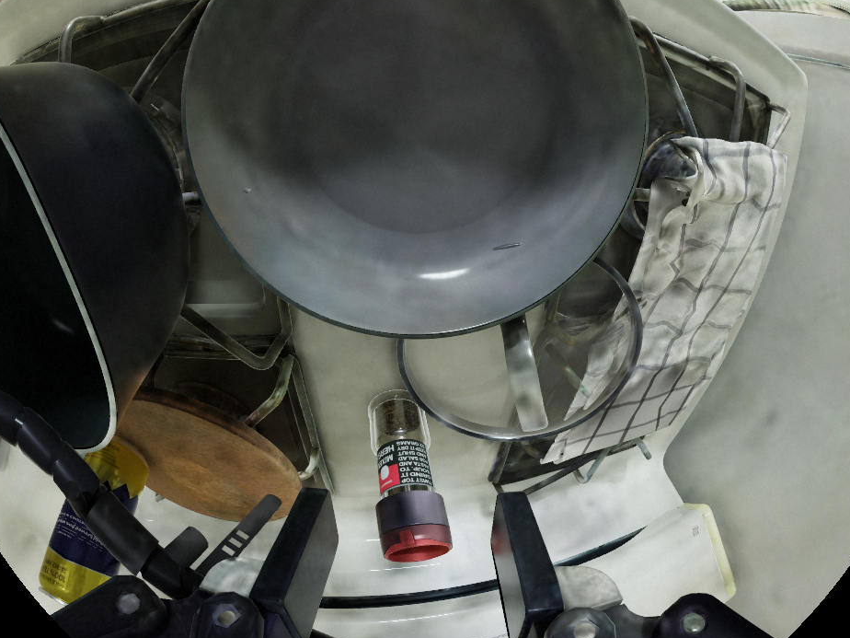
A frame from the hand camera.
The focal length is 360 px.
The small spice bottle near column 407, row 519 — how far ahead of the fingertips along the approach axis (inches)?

2.9 inches

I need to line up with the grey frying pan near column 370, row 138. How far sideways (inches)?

left by 1.0 inches

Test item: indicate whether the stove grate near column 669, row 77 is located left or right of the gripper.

right

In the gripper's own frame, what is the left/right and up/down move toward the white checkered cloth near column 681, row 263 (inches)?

right by 6.7 inches and up by 2.3 inches

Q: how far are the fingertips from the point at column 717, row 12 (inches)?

13.0 inches

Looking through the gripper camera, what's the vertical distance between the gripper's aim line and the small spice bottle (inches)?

down by 3.0 inches

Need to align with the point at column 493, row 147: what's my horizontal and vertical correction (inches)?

right by 1.5 inches and up by 4.6 inches

